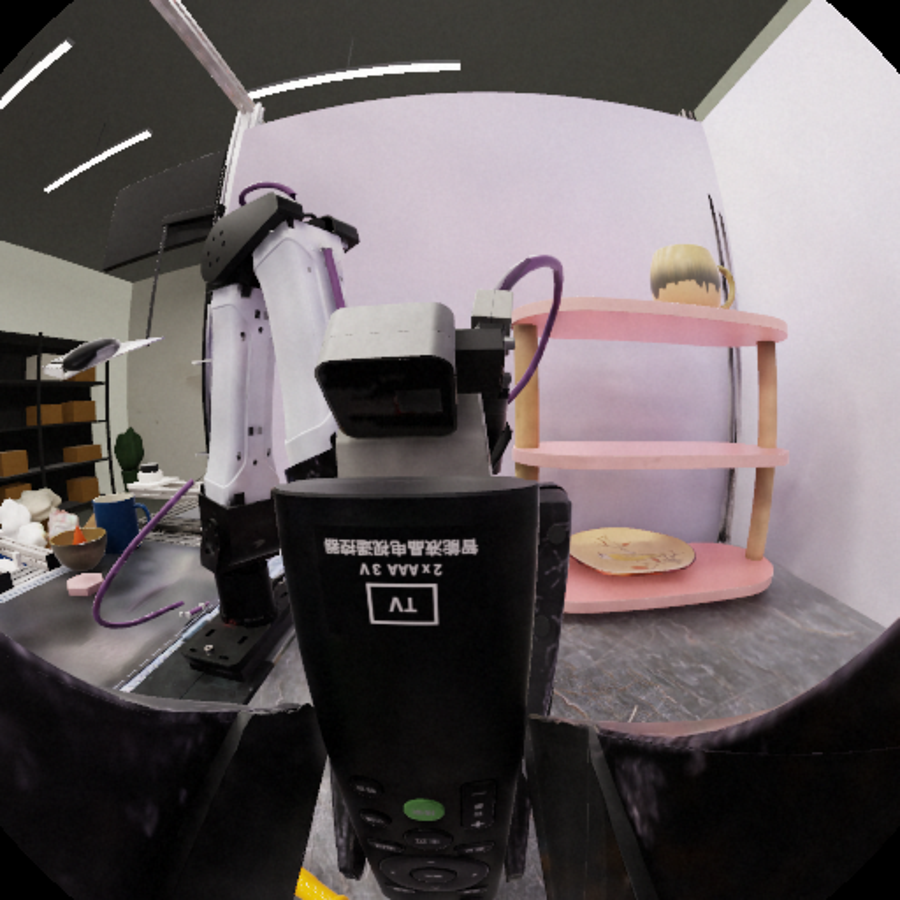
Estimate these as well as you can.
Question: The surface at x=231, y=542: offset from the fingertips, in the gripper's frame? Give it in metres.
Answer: Move the gripper 0.189 m left, 0.059 m down and 0.241 m forward.

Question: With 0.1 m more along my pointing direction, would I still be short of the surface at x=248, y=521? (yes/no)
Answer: Yes.

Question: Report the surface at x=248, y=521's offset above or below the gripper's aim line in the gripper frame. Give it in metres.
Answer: In the tool frame, the vertical correction needed to align with the surface at x=248, y=521 is 0.043 m down.

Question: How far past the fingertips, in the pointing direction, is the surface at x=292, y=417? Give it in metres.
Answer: The surface at x=292, y=417: 0.197 m.

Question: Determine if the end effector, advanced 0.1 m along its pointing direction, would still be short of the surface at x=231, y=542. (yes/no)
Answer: Yes.

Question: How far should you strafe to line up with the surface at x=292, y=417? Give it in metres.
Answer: Roughly 0.101 m left for the surface at x=292, y=417.

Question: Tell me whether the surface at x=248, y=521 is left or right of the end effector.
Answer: The answer is left.

